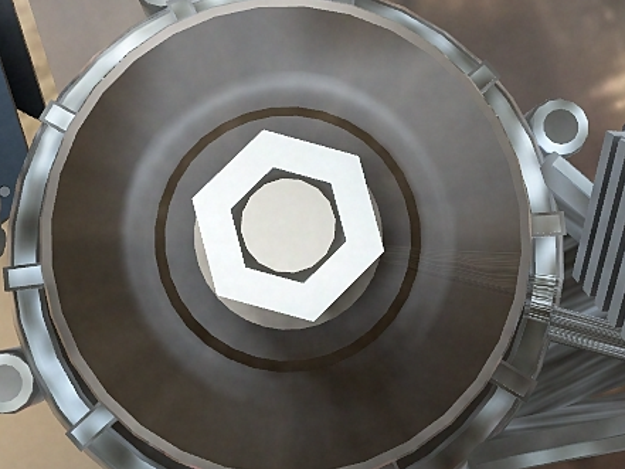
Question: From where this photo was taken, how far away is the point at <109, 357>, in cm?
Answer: Depth: 10.0 cm.

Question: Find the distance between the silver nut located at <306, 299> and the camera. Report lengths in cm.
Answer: Looks like 8.4 cm.

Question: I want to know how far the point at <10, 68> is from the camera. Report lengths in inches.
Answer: Close to 32.7 in.

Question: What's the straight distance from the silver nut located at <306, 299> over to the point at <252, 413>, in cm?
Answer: approx 2.8 cm

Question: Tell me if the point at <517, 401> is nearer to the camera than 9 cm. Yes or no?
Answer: No

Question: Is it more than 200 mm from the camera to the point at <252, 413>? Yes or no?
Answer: No

